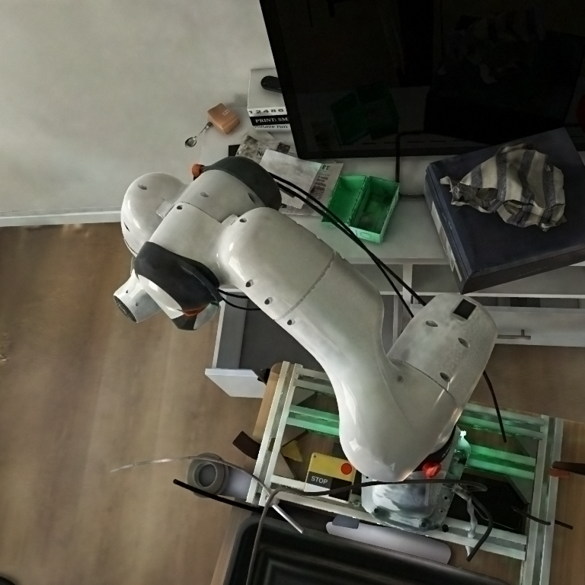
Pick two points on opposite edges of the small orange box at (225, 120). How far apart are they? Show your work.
Real size ≈ 7.9 cm
Edge pixels: (213, 108), (234, 129)
Size in the image = √((234 - 213)² + (129 - 108)²) = 30 px
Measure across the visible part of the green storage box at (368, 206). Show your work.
Real size ≈ 15.6 cm
Edge pixels: (332, 193), (391, 215)
Size in the image = √((391 - 332)² + (215 - 193)²) = 63 px
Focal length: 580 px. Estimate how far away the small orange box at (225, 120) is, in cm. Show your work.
Depth = focal length · real size / size in the image = 580 · 7.9 / 30 = 152.7 cm
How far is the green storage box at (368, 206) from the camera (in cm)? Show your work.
Depth = focal length · real size / size in the image = 580 · 15.6 / 63 = 143.6 cm
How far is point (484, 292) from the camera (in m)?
1.490
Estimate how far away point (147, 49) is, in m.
1.441
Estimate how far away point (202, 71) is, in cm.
150.0
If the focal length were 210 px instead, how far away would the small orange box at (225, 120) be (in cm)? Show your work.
Depth = focal length · real size / size in the image = 210 · 7.9 / 30 = 55.3 cm
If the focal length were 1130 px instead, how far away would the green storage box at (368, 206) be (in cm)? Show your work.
Depth = focal length · real size / size in the image = 1130 · 15.6 / 63 = 279.8 cm
